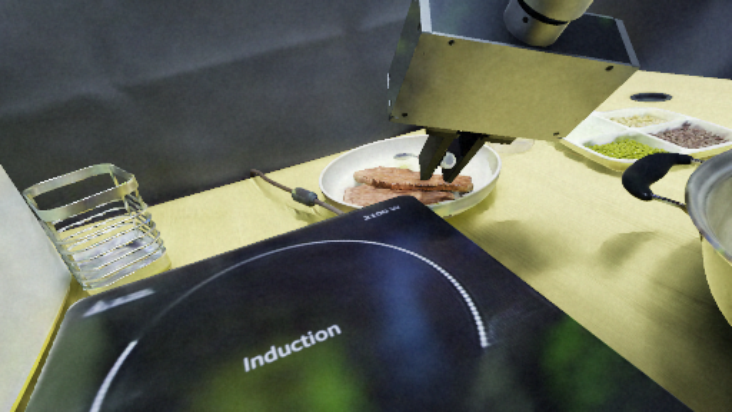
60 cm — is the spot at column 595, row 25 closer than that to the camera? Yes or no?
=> Yes.
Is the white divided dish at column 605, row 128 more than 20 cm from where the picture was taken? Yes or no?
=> Yes.
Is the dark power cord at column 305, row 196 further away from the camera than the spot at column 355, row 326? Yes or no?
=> Yes.
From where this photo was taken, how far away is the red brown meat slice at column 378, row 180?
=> 47.3 cm.
